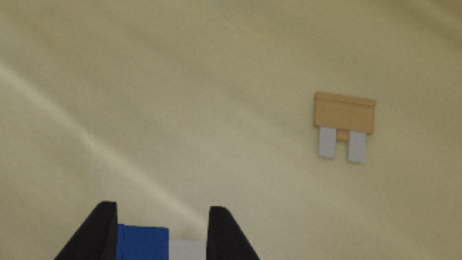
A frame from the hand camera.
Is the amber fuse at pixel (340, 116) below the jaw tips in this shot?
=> No.
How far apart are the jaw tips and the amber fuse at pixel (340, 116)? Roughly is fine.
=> It measures 3 in.
